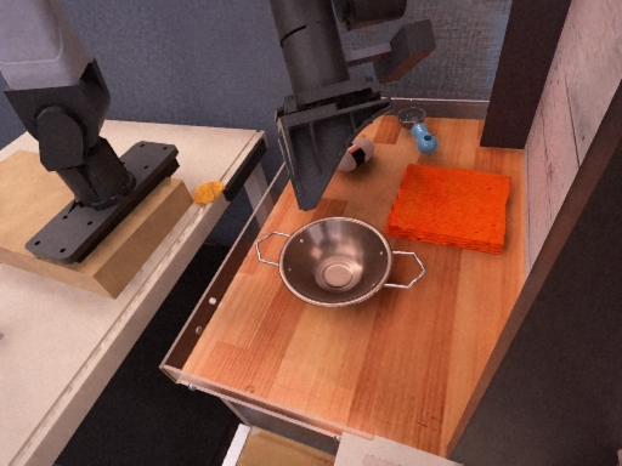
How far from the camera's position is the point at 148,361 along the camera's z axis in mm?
751

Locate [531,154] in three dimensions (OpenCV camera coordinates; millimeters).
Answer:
(227, -81, 382)

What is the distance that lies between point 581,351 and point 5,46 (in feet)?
1.382

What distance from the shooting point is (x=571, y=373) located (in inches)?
4.32

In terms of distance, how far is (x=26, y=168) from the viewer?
542mm

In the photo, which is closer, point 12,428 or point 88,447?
point 12,428

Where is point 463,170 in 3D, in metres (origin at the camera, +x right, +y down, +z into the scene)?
(0.167, -0.069, 0.406)

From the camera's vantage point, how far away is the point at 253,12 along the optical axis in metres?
0.506

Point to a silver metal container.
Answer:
[339,259]

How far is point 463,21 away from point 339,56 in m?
0.197

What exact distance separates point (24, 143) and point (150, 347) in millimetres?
463

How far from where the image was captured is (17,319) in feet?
1.368

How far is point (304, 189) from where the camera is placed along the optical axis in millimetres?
343

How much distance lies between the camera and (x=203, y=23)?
0.543m

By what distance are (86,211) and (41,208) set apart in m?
0.097

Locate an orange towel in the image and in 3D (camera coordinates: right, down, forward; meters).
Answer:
[444, 217], at (0.132, -0.015, 0.368)

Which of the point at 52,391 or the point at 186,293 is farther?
the point at 186,293

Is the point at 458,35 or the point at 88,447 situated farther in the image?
the point at 88,447

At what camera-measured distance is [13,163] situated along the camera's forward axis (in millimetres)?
556
